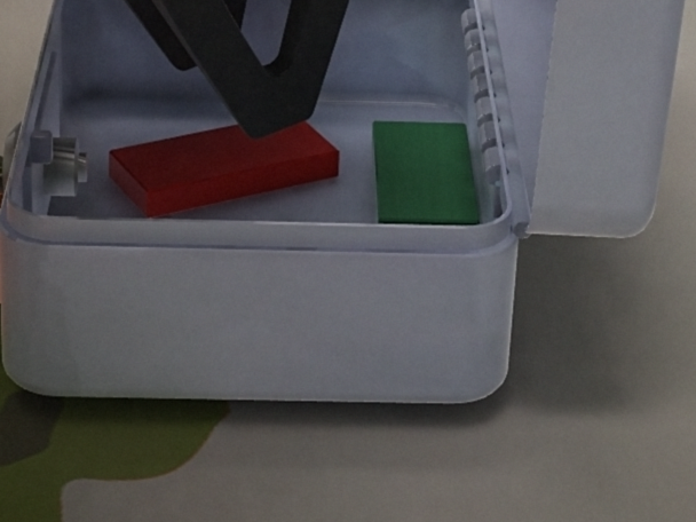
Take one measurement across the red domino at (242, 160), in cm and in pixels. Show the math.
Actual size ≈ 4.6 cm
Opposite edges: (118, 186), (330, 143)
Size in the image = √((330 − 118)² + (186 − 143)²) = 216 px
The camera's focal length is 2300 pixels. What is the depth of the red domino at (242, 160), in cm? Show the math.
Distance = focal length × actual size ÷ size in the image = 2300 × 4.6 ÷ 216 = 49.0 cm
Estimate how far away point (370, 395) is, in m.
0.413
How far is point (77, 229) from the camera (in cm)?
39.7
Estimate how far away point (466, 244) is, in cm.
40.2
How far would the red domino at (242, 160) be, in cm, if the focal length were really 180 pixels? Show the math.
Distance = focal length × actual size ÷ size in the image = 180 × 4.6 ÷ 216 = 3.8 cm
